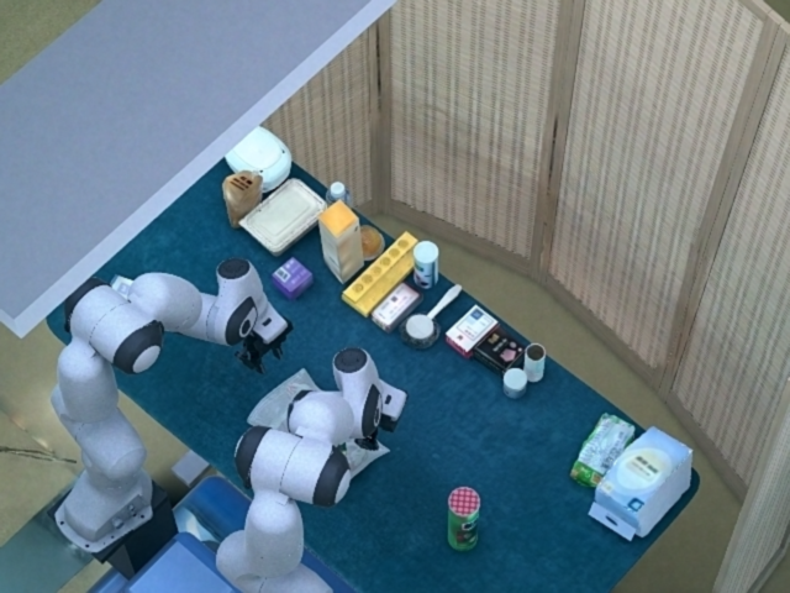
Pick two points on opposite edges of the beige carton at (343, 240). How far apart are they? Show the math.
Real span ≈ 9.3 cm
Edges: (322, 244), (361, 238)
Span in pixels = √((361 − 322)² + (244 − 238)²) = 39 px
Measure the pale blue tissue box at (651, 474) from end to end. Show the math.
Real span ≈ 23.7 cm
Edges: (608, 526), (679, 442)
Span in pixels = √((679 − 608)² + (526 − 442)²) = 110 px
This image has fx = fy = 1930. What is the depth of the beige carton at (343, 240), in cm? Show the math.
Distance = focal length × real span ÷ span in pixels = 1930 × 9.3 ÷ 39 = 460.2 cm
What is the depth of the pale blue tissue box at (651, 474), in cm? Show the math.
Distance = focal length × real span ÷ span in pixels = 1930 × 23.7 ÷ 110 = 415.8 cm
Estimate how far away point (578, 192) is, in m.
4.830
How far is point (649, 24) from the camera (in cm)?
406.0
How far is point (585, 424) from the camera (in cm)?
433.4
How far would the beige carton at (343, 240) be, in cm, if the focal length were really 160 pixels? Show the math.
Distance = focal length × real span ÷ span in pixels = 160 × 9.3 ÷ 39 = 38.2 cm
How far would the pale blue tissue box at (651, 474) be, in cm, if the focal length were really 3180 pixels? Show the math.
Distance = focal length × real span ÷ span in pixels = 3180 × 23.7 ÷ 110 = 685.1 cm
